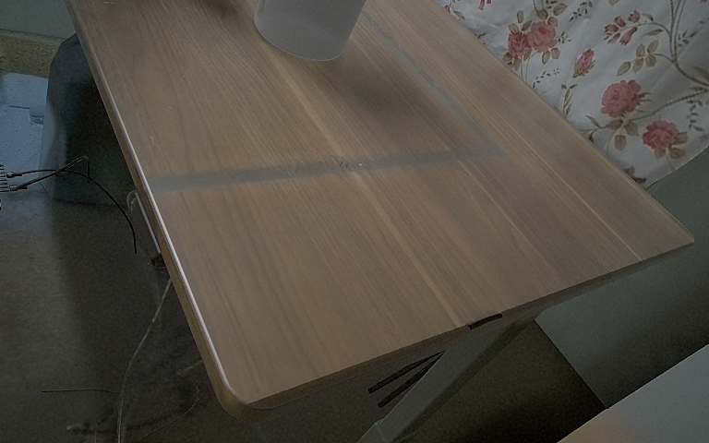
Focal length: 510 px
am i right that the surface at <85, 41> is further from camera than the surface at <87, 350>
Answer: No
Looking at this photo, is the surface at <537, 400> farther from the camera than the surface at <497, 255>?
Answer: Yes
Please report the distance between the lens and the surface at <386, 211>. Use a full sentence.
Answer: Measured from the camera, the surface at <386, 211> is 53.5 cm away.
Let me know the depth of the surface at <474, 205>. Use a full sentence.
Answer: The photo places the surface at <474, 205> at a depth of 60.5 cm.
